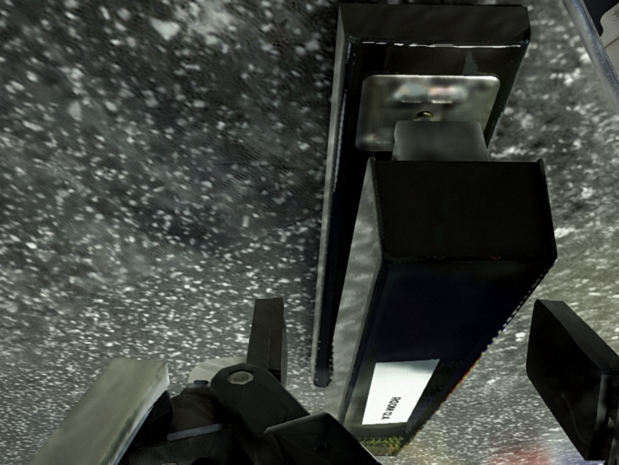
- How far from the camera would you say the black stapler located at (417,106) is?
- Seen from the camera, the black stapler located at (417,106) lies at a depth of 12.8 cm.
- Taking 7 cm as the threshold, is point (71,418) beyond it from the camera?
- yes
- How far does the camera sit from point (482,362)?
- From the viewpoint of this photo, point (482,362) is 26.2 cm away.
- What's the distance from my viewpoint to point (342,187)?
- The z-distance from the camera to point (342,187) is 15.0 cm.
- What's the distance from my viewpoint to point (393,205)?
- Looking through the camera, point (393,205) is about 10.0 cm away.
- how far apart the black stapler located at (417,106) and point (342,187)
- Straight-line distance, the black stapler located at (417,106) to point (342,187): 3.0 cm.
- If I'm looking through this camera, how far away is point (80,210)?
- From where the picture was taken, point (80,210) is about 17.6 cm away.
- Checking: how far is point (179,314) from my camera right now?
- The z-distance from the camera to point (179,314) is 22.5 cm.
